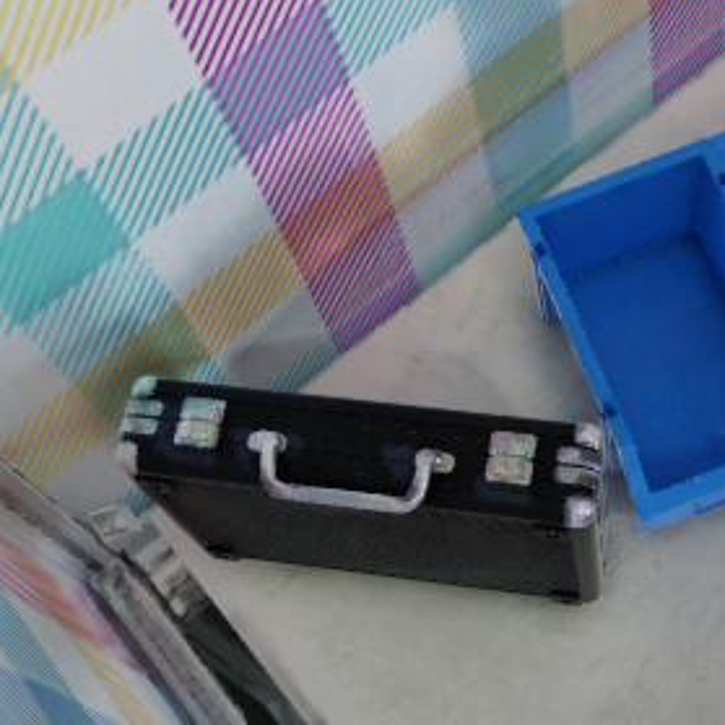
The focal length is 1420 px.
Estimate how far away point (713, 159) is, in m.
1.027
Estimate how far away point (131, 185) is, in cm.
85.2
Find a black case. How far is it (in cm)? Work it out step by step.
Position in the image: (385, 515)
Endpoints: (117, 463), (610, 518)
Size in pixels = sqrt((610 - 117)**2 + (518 - 463)**2) = 496 px
Real size ~ 30.6 cm
Distance = focal length * real size / size in pixels = 1420 * 30.6 / 496 = 87.6 cm
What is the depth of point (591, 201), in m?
1.033
